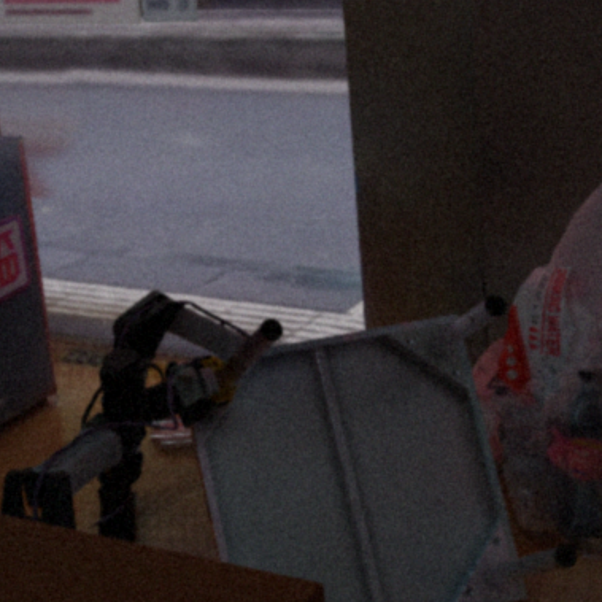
> Measure how much further back the surface at (361,154) is relative to the translucent plastic bag at (521,418). (in centimeters) No need to be exact. Digits only.
57
> distance from camera to the surface at (474,75) (centimeters)? No need to be exact. Digits only.
297
> What is the distance between the camera and the surface at (586,124) (centimeters)? No need to be exact. Digits only.
286
